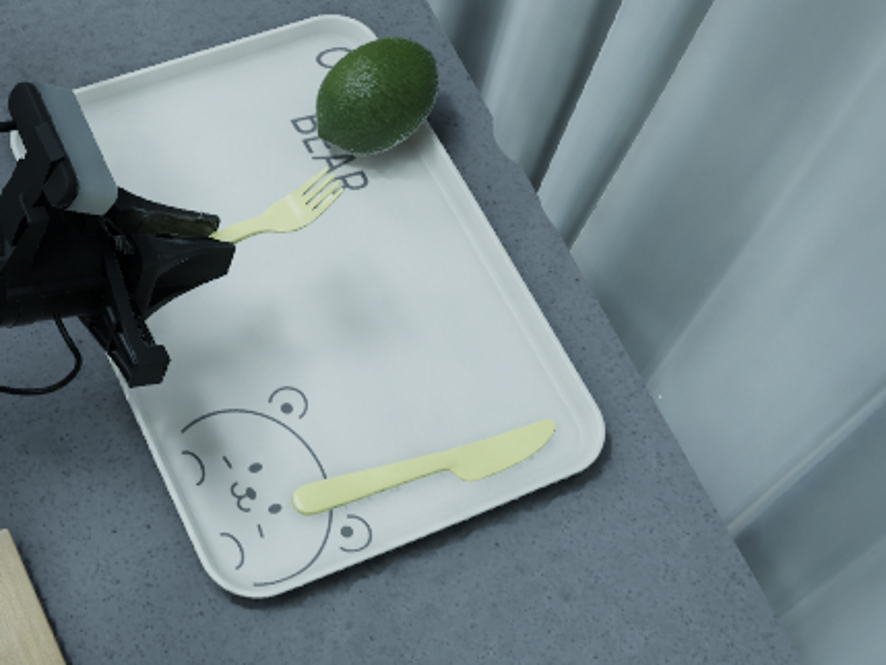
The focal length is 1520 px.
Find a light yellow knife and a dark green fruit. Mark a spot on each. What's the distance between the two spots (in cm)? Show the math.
Light yellow knife: at (473, 465), depth ~ 89.8 cm
Dark green fruit: at (356, 108), depth ~ 95.1 cm
Gap across the image ~ 23.2 cm
Depth gap = 95.1 - 89.8 = 5.3 cm
Total distance = sqrt(gap across the image**2 + depth gap**2) = sqrt(23.2**2 + 5.3**2) = 23.8 cm
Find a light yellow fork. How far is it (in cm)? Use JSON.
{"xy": [281, 213], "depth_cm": 86.5}
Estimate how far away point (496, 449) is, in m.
0.90
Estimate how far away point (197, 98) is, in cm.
101.3
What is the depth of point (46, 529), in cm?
87.2
